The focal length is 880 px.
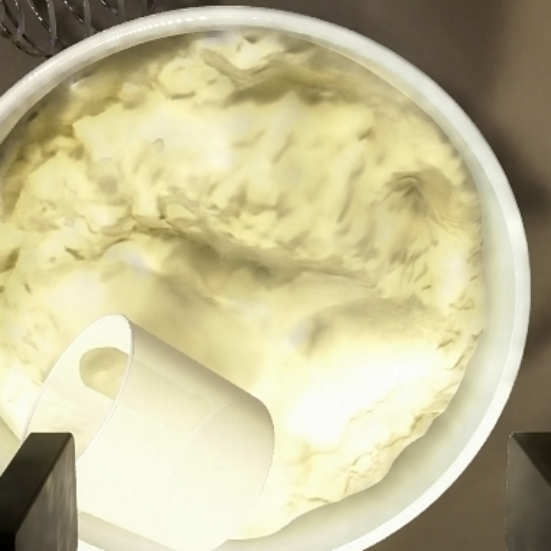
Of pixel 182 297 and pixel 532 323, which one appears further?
pixel 532 323

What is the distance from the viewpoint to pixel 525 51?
0.931 feet

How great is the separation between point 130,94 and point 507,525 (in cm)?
14.2

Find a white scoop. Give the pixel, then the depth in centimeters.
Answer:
[186,468], 20.5 centimeters

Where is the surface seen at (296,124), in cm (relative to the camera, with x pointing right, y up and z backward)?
(0.6, 4.1, -23.5)

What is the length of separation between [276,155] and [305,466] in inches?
3.80

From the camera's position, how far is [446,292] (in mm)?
253

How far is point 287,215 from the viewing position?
231 millimetres

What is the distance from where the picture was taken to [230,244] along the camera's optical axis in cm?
23.5

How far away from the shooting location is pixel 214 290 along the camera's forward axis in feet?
0.79

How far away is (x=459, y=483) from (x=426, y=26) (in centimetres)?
17.2

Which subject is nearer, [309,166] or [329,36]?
[329,36]

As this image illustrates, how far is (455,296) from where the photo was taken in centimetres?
25.3

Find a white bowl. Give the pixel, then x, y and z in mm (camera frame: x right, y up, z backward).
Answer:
(440,442), at (49, -49, -262)

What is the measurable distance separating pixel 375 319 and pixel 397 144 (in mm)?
52

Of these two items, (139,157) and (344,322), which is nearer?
(139,157)

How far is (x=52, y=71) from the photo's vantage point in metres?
0.21

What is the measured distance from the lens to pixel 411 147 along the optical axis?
23.7 cm

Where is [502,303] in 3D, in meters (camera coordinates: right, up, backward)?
(0.063, -0.008, -0.245)
